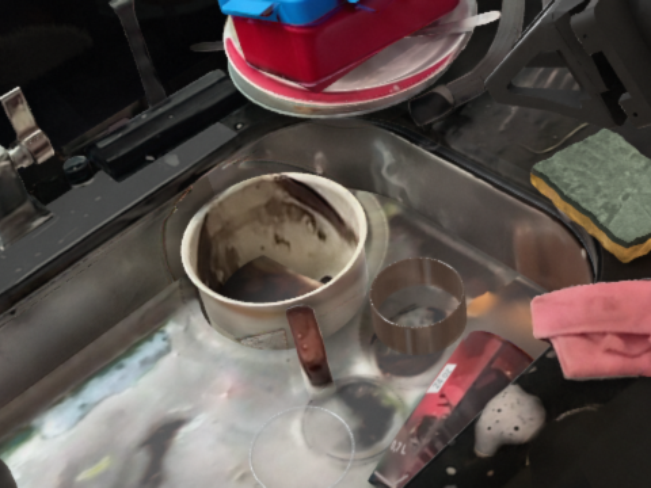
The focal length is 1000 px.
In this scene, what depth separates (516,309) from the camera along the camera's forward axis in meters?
0.816

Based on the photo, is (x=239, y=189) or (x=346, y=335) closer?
(x=346, y=335)

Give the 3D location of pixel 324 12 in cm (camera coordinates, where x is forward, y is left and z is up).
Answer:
(75.4, 0.1, 17.4)

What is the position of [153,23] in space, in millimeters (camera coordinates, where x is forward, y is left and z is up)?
(897, 153, 197)

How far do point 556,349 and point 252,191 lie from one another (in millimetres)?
334

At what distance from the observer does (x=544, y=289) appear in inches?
32.57

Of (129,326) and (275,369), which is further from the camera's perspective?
(129,326)

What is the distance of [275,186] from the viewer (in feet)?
2.901

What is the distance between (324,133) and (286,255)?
12.2cm

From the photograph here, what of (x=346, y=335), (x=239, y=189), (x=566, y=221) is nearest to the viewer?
(x=566, y=221)

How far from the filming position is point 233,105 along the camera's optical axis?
88.7 centimetres

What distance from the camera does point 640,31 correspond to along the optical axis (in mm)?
462

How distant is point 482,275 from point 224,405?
241 millimetres

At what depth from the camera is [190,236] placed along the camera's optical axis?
2.770 ft

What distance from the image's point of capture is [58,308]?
2.680 ft

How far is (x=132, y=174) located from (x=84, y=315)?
124mm

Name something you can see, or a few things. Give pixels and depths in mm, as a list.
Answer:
- brown glass (448, 274): 822 mm
- cream saucepan (332, 218): 890 mm
- long black bar (126, 151): 844 mm
- pink cloth (589, 343): 651 mm

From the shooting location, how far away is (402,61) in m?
0.852
